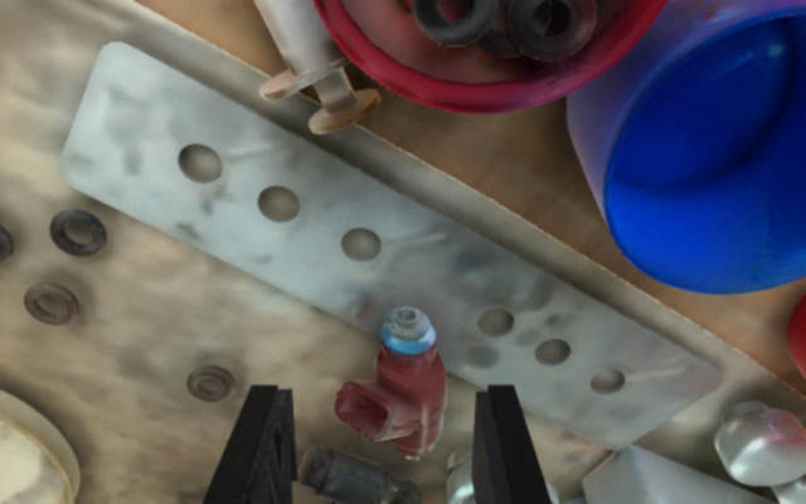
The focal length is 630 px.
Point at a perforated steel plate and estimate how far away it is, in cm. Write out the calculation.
Position in the image: (297, 251)
Endpoints: (80, 103), (661, 423)
Size in the image = √((661 - 80)² + (423 - 103)²) = 663 px
Real size ≈ 18.4 cm
Distance = focal length × real size / size in the image = 630 × 18.4 / 663 = 17.5 cm
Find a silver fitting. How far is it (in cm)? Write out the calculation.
Position in the image: (771, 459)
Endpoints: (760, 402), (760, 486)
Size in the image = 486 - 402 = 84 px
Real size ≈ 2.5 cm
Distance = focal length × real size / size in the image = 630 × 2.5 / 84 = 18.8 cm
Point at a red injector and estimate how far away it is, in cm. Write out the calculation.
Position in the image: (413, 421)
Endpoints: (372, 439), (435, 342)
Size in the image = √((435 - 372)² + (439 - 342)²) = 116 px
Real size ≈ 2.9 cm
Distance = focal length × real size / size in the image = 630 × 2.9 / 116 = 15.8 cm
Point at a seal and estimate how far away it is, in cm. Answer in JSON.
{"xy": [529, 38], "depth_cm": 10.1}
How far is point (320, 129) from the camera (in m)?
0.134
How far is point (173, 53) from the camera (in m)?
0.139
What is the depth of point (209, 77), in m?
0.142
